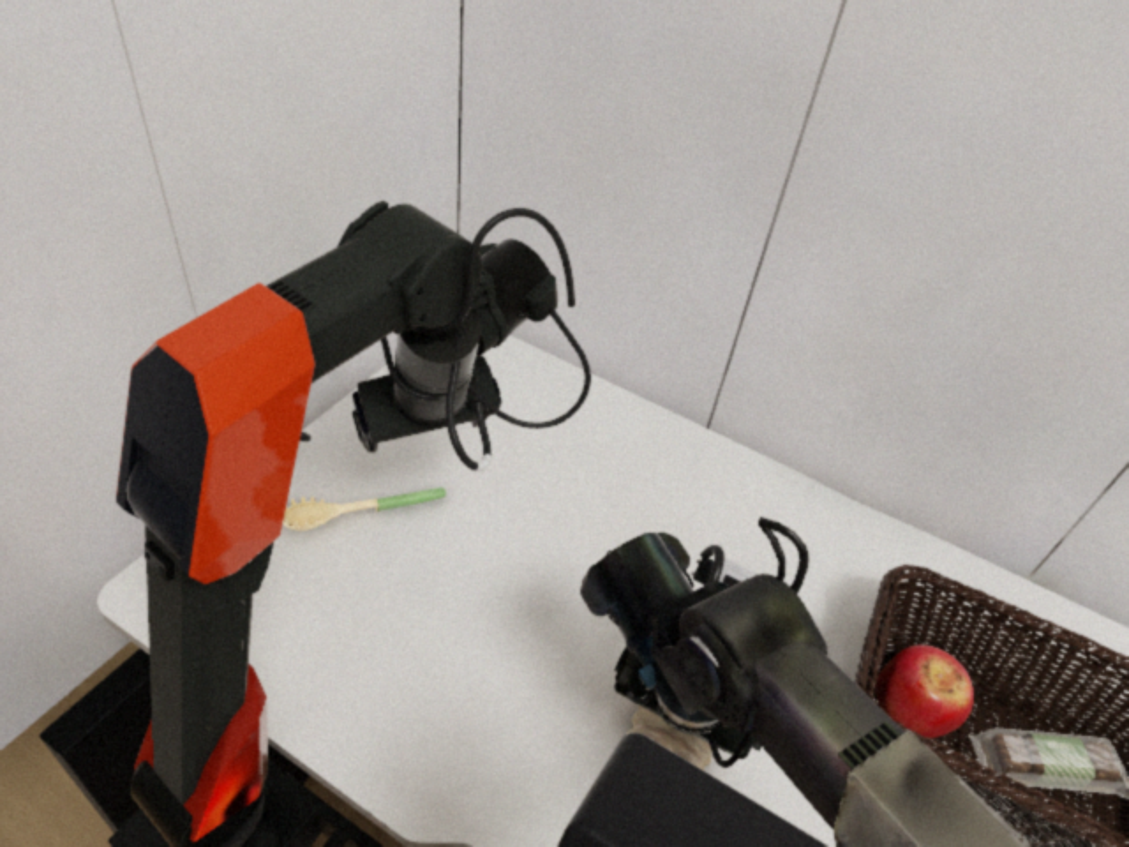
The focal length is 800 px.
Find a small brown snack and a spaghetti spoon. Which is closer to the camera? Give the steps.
Small brown snack: at (1031, 768), depth ~ 70.0 cm
Spaghetti spoon: at (300, 519), depth ~ 86.0 cm
Depths: 70.0 < 86.0
Closer: small brown snack
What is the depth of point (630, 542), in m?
0.537
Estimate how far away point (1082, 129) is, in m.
0.646
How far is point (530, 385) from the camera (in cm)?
105.9
